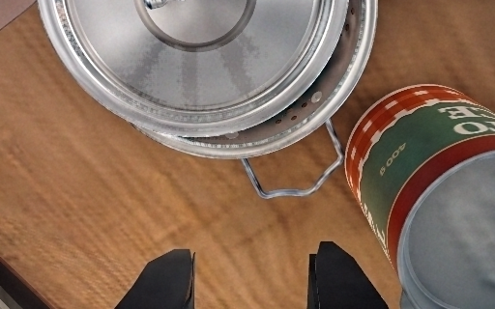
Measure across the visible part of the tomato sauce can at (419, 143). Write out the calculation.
Physical size ~ 6.3 cm
Edges: (365, 217), (458, 91)
Size in pixels = sqrt((458 - 365)**2 + (217 - 91)**2) = 157 px
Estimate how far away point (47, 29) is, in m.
0.185
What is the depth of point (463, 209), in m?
0.177
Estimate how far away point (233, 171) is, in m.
0.250
